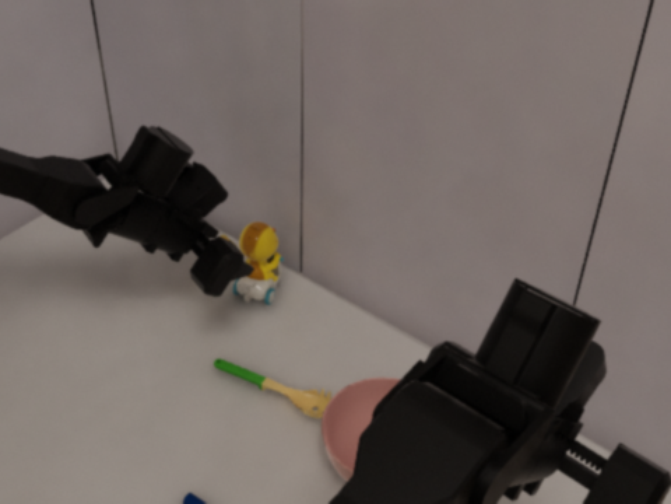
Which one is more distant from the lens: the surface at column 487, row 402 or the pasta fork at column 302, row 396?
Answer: pasta fork at column 302, row 396
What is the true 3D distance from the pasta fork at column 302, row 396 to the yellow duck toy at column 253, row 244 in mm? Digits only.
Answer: 219
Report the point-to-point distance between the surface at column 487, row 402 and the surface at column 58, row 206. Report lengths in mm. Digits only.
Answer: 580
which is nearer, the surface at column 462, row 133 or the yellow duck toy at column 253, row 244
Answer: surface at column 462, row 133
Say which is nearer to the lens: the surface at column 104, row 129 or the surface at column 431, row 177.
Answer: surface at column 431, row 177
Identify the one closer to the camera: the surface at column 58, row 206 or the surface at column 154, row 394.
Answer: surface at column 58, row 206
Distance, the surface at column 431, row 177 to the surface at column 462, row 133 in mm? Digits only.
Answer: 82
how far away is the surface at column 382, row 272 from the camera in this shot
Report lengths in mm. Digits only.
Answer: 1227
